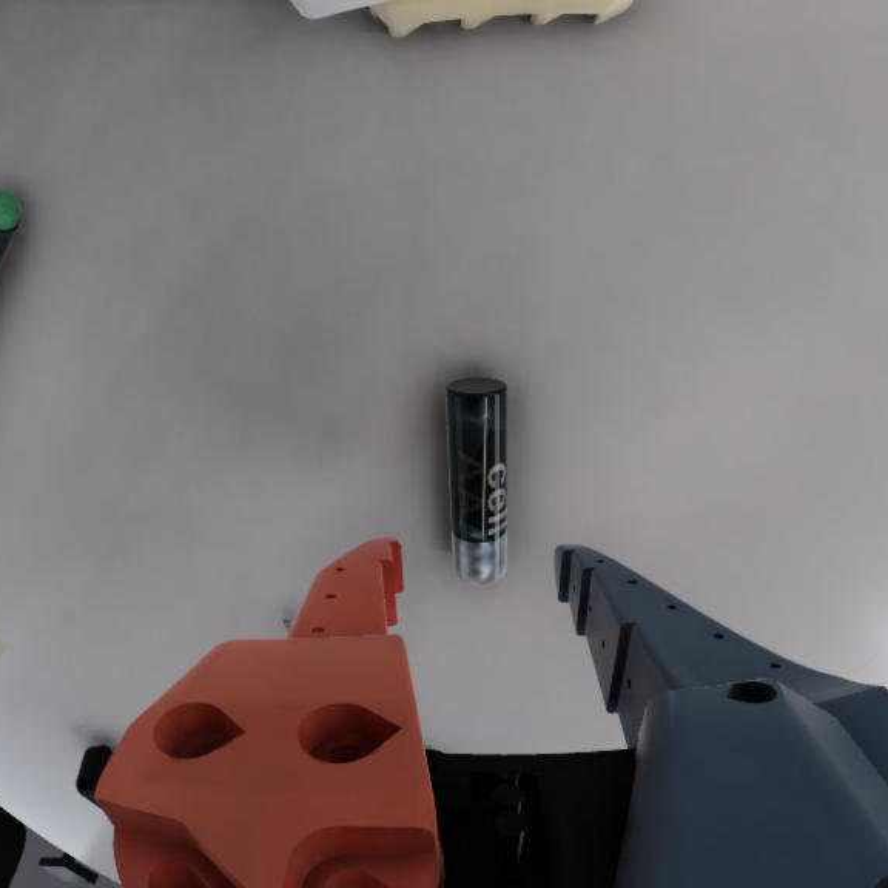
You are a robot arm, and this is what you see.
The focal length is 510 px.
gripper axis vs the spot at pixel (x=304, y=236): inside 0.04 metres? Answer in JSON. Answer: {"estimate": false}
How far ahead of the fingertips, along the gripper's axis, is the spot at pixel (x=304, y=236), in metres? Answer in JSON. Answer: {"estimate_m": 0.014}
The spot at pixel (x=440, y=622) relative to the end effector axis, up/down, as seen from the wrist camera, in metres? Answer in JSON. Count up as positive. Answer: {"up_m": -0.039}
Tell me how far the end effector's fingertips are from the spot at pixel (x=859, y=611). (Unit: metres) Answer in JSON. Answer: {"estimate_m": 0.174}
